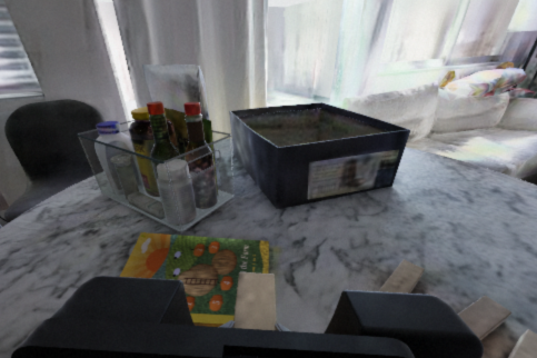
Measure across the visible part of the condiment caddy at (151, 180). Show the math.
Actual size ≈ 27.1 cm
Edges: (96, 180), (233, 182)
Size in pixels = √((233 - 96)² + (182 - 180)²) = 137 px
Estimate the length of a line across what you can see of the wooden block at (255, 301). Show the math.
Actual size ≈ 2.5 cm
Edges: (235, 300), (275, 302)
Size in pixels = √((275 - 235)² + (302 - 300)²) = 40 px
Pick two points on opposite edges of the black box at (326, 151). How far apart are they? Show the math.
Actual size ≈ 34.6 cm
Edges: (239, 161), (405, 143)
Size in pixels = √((405 - 239)² + (161 - 143)²) = 167 px
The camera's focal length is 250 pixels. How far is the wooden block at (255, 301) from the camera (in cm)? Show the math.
Distance = focal length · actual size / size in pixels = 250 · 2.5 / 40 = 15.6 cm
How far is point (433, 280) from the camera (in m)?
0.321
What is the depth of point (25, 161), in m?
1.208
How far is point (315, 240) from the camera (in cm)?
39.1
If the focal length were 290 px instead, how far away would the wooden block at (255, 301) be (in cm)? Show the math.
Distance = focal length · actual size / size in pixels = 290 · 2.5 / 40 = 18.1 cm
